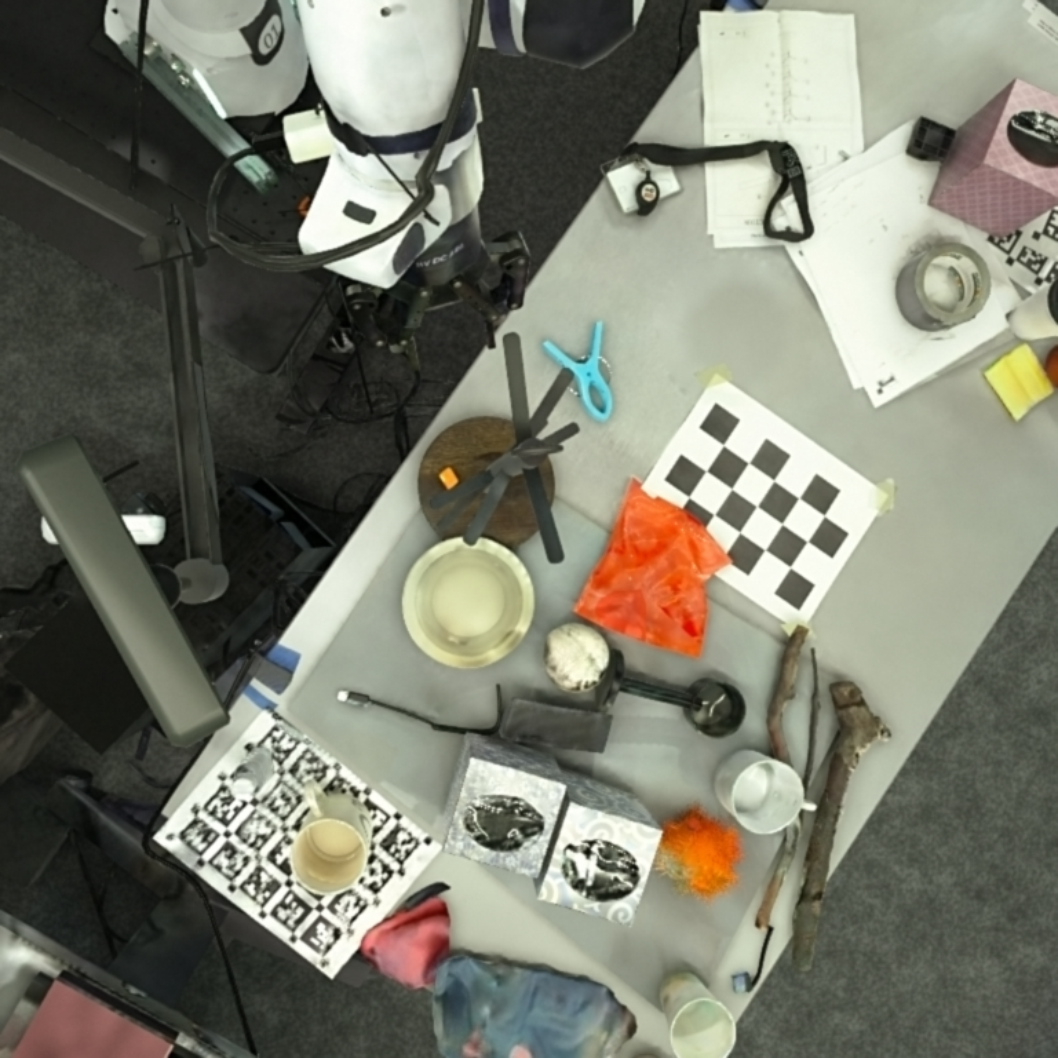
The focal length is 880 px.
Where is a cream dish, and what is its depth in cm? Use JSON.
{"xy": [453, 579], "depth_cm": 109.1}
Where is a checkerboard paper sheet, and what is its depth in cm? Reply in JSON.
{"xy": [748, 477], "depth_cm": 113.3}
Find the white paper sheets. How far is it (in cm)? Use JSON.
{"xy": [852, 227], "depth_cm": 114.4}
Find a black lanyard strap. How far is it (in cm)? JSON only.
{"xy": [650, 152], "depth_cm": 110.6}
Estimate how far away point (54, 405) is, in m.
1.768
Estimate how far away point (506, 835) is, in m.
0.968
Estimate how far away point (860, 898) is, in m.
1.913
